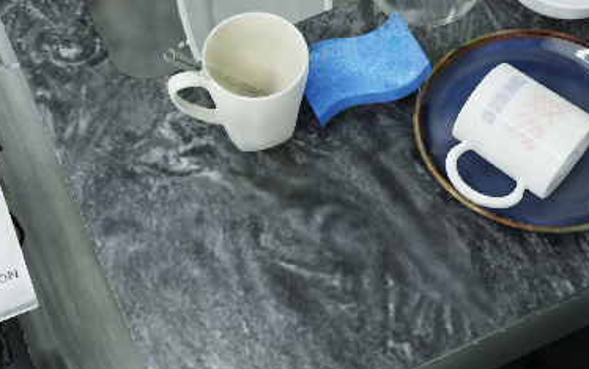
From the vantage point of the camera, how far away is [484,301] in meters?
0.869

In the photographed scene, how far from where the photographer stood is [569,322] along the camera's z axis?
0.968 metres

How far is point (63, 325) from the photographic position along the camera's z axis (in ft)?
5.756

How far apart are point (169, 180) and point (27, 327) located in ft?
3.100

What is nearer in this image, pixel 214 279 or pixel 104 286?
pixel 214 279

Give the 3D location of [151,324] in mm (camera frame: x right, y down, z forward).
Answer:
(-123, 121, 854)

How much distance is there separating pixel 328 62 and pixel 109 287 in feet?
3.200

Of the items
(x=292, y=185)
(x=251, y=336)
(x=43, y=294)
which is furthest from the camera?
(x=43, y=294)

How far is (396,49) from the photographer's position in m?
0.929

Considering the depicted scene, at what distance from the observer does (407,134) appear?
94.4 centimetres

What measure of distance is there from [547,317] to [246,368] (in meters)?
0.274

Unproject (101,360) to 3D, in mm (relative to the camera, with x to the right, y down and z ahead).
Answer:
(-338, 308, 1727)

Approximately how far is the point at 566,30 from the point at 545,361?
60.7 centimetres

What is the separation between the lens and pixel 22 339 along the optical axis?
5.421 feet

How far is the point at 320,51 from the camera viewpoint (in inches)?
37.20

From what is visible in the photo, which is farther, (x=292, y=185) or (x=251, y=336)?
(x=292, y=185)

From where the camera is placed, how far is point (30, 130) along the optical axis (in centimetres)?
193.9
